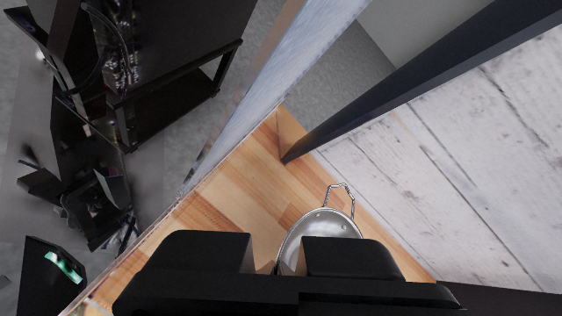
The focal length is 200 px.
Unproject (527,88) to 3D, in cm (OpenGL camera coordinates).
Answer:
(17.0, 4.8, -14.2)

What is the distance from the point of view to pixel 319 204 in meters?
0.269

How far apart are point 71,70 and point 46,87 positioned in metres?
0.565

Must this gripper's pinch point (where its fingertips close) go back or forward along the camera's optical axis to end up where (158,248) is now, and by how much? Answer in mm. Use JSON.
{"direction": "back", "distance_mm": 104}

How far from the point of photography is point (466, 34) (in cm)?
12.2

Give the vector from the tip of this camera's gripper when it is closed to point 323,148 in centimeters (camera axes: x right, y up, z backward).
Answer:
(6.0, 9.0, -12.4)

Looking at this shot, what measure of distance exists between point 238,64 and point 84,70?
83.2cm

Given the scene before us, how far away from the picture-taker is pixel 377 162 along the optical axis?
245mm

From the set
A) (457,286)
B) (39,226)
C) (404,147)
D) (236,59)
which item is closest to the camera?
(404,147)

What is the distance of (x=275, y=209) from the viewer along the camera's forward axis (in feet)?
0.764

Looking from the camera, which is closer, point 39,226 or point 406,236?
point 406,236

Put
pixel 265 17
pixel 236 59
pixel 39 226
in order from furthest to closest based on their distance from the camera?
pixel 265 17 → pixel 236 59 → pixel 39 226

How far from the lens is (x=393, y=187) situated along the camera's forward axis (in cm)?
25.7

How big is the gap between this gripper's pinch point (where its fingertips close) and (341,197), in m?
0.173

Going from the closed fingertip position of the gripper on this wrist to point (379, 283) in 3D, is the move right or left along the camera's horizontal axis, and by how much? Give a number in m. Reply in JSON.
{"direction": "right", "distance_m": 0.021}

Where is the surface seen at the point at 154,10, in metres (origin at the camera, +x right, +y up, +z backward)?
(-0.193, 0.226, -0.314)

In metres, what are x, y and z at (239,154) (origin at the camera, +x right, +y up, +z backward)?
(-0.048, 0.004, -0.233)

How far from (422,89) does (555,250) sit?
0.245 m

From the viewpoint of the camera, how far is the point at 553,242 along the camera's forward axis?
0.204 meters

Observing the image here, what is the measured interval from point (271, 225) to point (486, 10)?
0.231m

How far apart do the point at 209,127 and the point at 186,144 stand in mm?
114

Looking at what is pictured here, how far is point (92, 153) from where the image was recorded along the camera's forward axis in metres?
0.573

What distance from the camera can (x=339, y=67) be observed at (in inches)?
59.69

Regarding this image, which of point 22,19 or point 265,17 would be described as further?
point 265,17

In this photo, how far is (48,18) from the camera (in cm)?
33.6

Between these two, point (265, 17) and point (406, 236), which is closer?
point (406, 236)

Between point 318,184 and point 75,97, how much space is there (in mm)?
358
